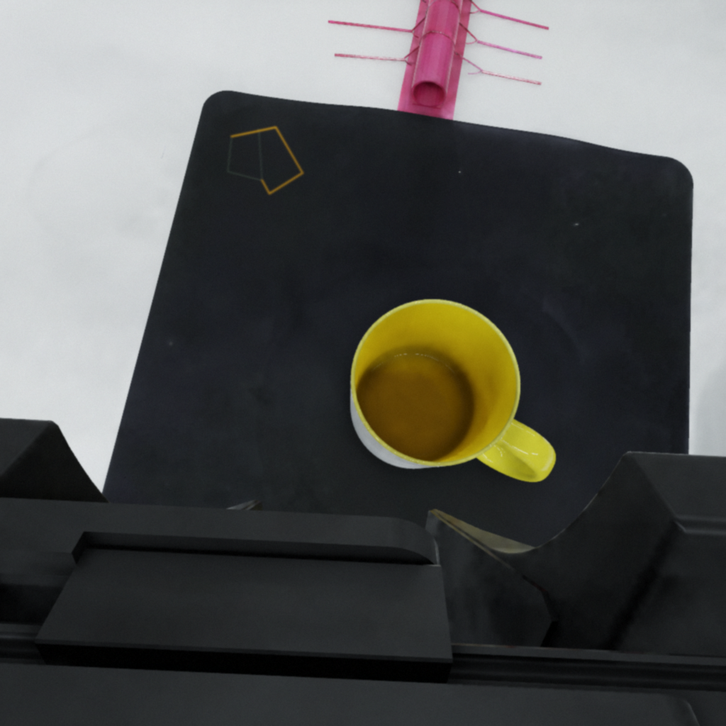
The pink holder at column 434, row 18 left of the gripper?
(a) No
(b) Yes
(a)
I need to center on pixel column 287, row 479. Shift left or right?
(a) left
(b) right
(a)
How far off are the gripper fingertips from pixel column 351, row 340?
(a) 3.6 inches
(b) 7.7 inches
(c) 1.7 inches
(b)
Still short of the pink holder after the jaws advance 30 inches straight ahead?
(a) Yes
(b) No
(b)
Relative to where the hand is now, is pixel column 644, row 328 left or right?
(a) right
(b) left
(a)
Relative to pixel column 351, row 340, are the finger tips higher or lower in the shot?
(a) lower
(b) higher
(a)
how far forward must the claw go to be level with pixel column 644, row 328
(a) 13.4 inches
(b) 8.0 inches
(b)
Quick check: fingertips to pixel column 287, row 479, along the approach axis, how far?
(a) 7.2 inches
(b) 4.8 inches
(b)
